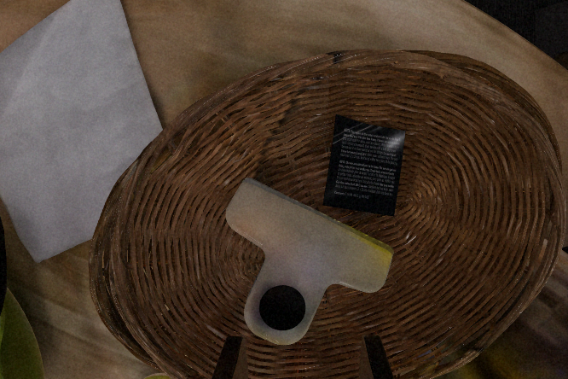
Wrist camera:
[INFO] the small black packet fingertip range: 101 mm
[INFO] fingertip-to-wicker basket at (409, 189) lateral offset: 61 mm right
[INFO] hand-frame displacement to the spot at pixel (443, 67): 63 mm right, 118 mm up, 25 mm forward
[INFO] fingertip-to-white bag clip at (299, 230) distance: 61 mm
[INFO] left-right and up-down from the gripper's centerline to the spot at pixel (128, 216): 79 mm left, 51 mm up
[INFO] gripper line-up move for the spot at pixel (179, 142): 54 mm left, 84 mm up
